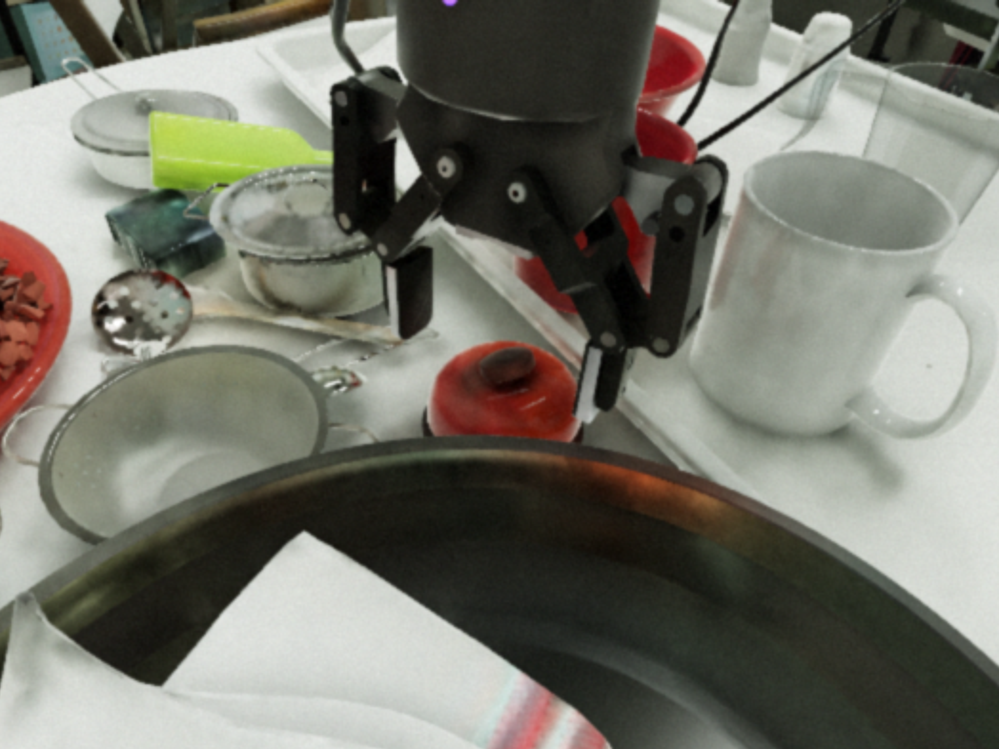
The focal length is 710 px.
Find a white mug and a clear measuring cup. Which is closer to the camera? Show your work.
White mug: at (780, 300), depth ≈ 27.7 cm
Clear measuring cup: at (954, 117), depth ≈ 37.2 cm
Depths: 27.7 < 37.2
Answer: white mug
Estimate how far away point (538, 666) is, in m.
0.237
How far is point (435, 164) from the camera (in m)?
0.231
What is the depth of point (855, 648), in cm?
21.2
